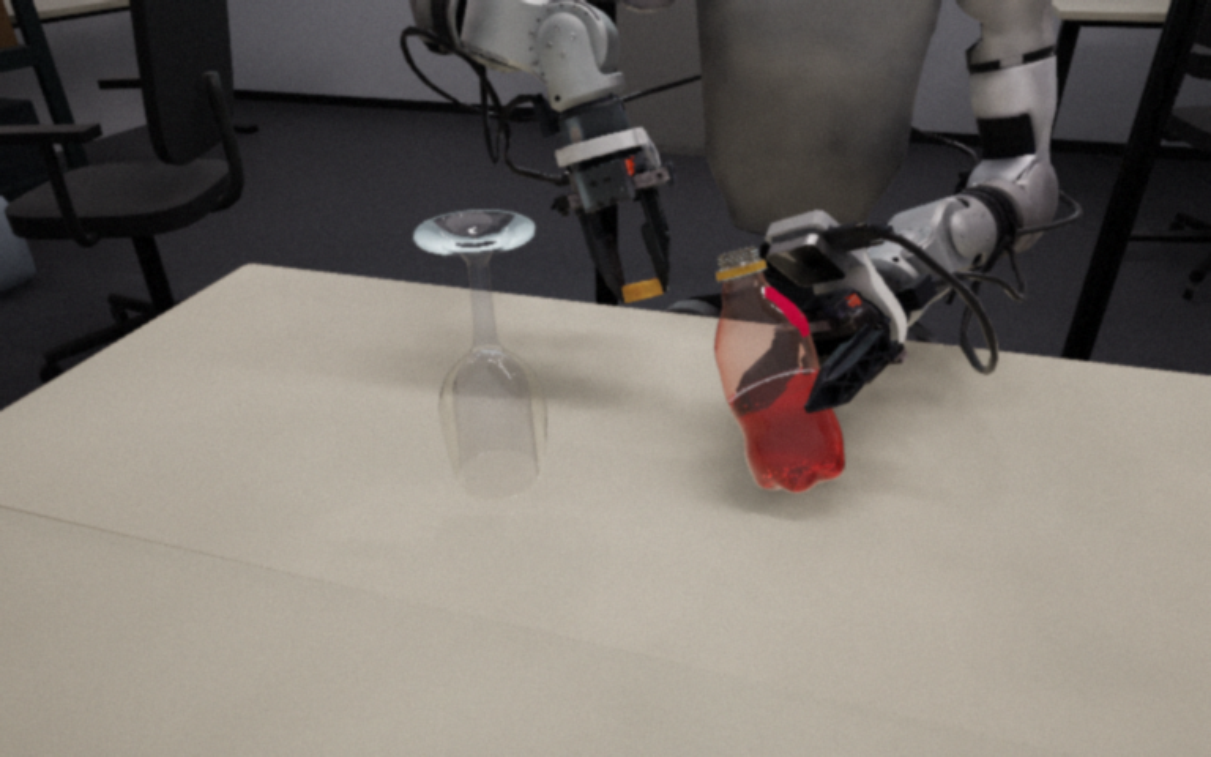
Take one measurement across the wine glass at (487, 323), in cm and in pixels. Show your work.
Actual size ~ 18.4 cm
Opposite edges: (471, 209), (512, 498)
Apparent size = sqrt((512 - 471)**2 + (498 - 209)**2) = 292 px
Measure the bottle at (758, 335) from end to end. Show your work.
Actual size ~ 15.5 cm
Opposite edges: (732, 251), (807, 490)
Apparent size = sqrt((807 - 732)**2 + (490 - 251)**2) = 250 px
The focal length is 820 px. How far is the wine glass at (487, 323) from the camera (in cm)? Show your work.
Depth = focal length * actual size / apparent size = 820 * 18.4 / 292 = 51.7 cm
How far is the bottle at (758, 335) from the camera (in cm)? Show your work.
Depth = focal length * actual size / apparent size = 820 * 15.5 / 250 = 50.8 cm
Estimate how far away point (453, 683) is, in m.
0.412
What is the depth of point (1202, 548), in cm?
48.7
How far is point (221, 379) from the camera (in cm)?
67.6
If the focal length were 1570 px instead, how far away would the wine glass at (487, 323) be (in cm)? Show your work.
Depth = focal length * actual size / apparent size = 1570 * 18.4 / 292 = 98.9 cm
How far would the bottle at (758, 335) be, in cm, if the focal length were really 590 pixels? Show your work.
Depth = focal length * actual size / apparent size = 590 * 15.5 / 250 = 36.6 cm
